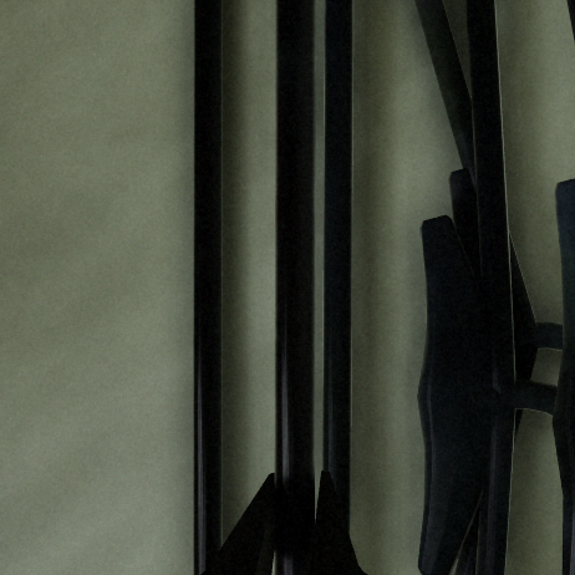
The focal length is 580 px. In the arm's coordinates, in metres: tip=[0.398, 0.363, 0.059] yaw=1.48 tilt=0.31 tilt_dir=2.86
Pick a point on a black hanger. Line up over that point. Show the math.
Black hanger: pixel (454, 393)
Where the gripper would land: (305, 413)
Error right in the image ≈ 0.036 m
Error up in the image ≈ 0.008 m
Image right, in the arm's axes = (cos(yaw), sin(yaw)) = (cos(1.48), sin(1.48)) = (0.091, 0.996)
Image up, in the arm's axes = (-sin(yaw), cos(yaw)) = (-0.996, 0.091)
Move = error right · image right + error up · image up = 0.036 · (0.091, 0.996) + 0.008 · (-0.996, 0.091) = (-0.005, 0.037) m
New position = tip + move = (0.398, 0.363) + (-0.005, 0.037) = (0.393, 0.400) m
Distance to move = √((-0.005)² + 0.037²) = 0.037 m
Lined up before moving (within 0.02 m)? 0.037 ≥ 0.02, so no
